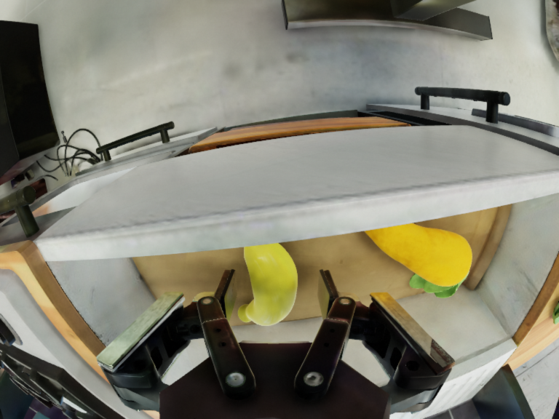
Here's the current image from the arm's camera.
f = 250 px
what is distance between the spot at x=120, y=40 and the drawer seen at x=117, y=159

Approximately 376 millimeters.

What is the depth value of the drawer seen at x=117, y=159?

Approximately 432 millimeters.

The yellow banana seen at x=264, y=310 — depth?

Approximately 157 millimeters.

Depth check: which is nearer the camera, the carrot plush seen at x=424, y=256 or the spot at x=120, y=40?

The carrot plush seen at x=424, y=256.

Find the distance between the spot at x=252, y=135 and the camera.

Approximately 300 millimeters.

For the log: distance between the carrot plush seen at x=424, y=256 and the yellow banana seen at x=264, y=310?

Approximately 112 millimeters.

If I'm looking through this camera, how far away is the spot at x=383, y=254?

Approximately 181 millimeters.

